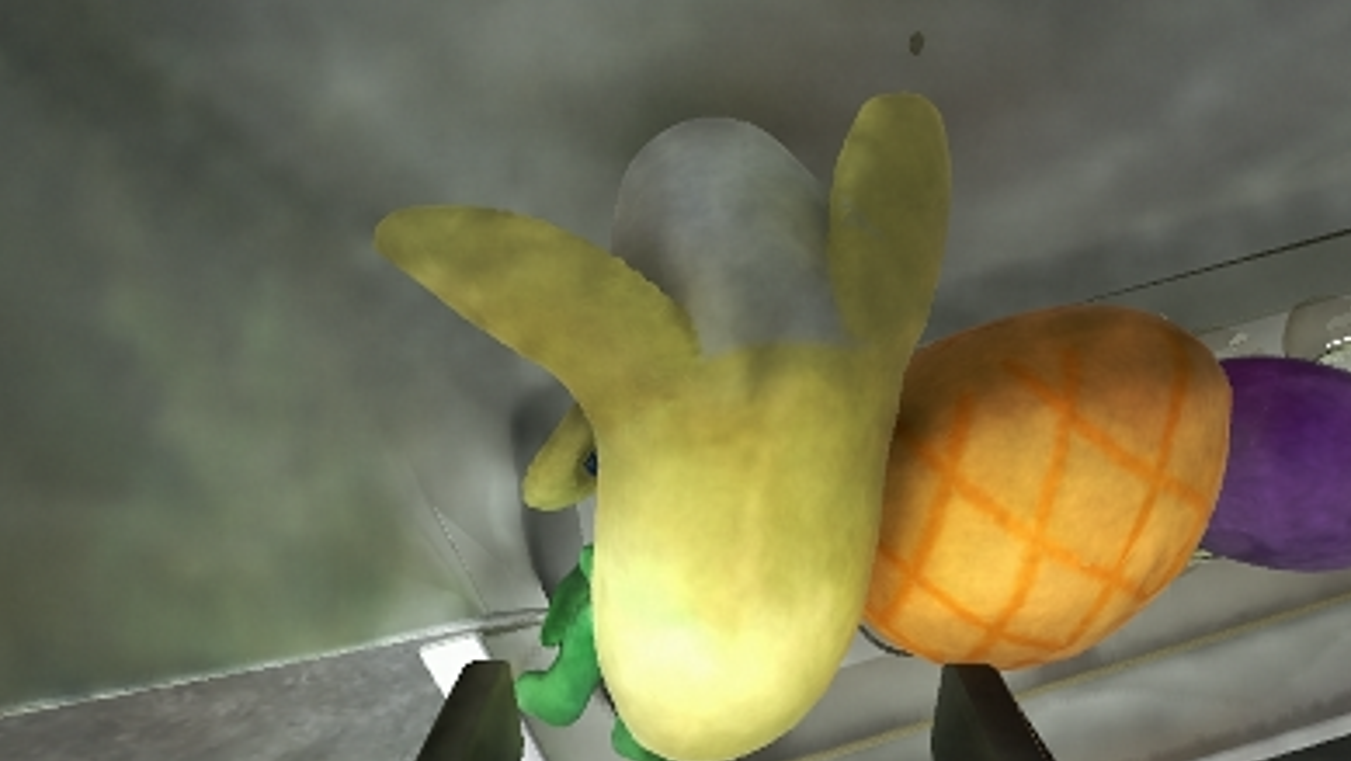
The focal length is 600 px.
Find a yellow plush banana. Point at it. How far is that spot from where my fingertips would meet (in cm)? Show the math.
Where the fingertips would meet: pixel (729, 675), depth ≈ 10.5 cm
Yellow plush banana: pixel (727, 429), depth ≈ 8.9 cm
Ahead = object depth - fingertip depth = 8.9 - 10.5 = -1.6 cm
Right of the fingertips ≈ -0.1 cm
Down from the fingertips ≈ -4.3 cm
Distance = sqrt(ahead^2 + right^2 + down^2) = sqrt((-1.6)^2 + (-0.1)^2 + (-4.3)^2) = 4.6 cm
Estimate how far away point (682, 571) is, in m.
0.091
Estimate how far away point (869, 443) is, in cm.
9.7
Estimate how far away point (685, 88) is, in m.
0.121
